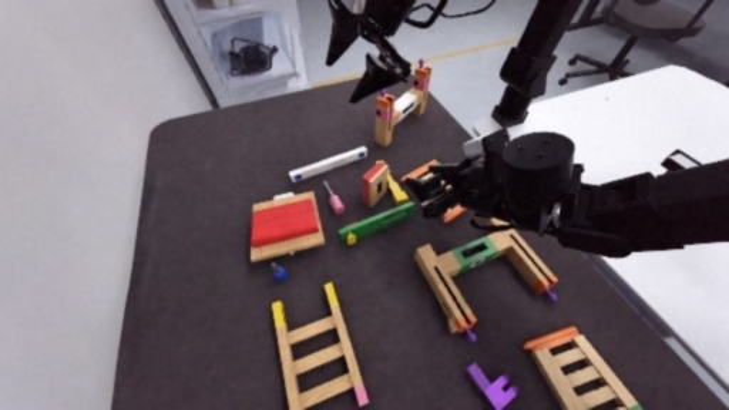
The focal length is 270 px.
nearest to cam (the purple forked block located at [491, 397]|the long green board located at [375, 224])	purple forked block
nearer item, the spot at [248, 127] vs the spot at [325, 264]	spot at [325, 264]
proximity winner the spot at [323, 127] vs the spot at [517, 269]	spot at [517, 269]
